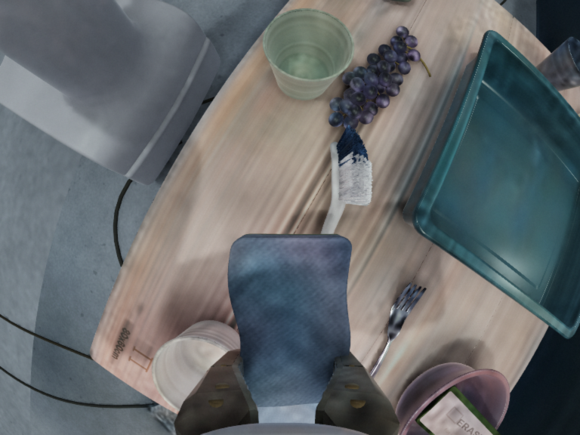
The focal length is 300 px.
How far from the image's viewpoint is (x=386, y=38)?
31.8 centimetres

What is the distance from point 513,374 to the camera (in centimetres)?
33.1

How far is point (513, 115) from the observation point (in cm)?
32.3

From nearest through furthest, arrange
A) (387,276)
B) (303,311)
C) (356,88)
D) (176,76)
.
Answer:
1. (303,311)
2. (356,88)
3. (387,276)
4. (176,76)

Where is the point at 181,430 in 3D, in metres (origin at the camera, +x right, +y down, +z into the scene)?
(-0.044, 0.087, 0.093)

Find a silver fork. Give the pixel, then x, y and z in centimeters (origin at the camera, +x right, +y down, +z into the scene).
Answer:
[396,312], at (12.4, 11.0, 31.8)

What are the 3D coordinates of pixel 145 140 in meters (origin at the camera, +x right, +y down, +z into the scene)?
(-0.298, -0.159, 0.549)

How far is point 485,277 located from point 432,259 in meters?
0.081

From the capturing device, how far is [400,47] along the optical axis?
0.291 m

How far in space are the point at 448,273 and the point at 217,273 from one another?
27.1cm

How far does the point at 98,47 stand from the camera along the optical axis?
31.5 cm

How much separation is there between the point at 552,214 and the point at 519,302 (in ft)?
0.628

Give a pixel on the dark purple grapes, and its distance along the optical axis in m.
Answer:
[361,94], 0.288 m

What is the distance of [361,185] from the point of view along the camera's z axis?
270mm

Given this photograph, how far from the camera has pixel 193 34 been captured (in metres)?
0.516

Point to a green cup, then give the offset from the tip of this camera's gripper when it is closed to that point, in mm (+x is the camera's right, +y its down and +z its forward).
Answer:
[322, 48], offset (37, -285, 97)

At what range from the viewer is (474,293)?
0.325 m

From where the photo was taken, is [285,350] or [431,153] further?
[431,153]

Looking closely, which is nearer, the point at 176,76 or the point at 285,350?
the point at 285,350

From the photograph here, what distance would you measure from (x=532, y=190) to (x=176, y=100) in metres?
0.671
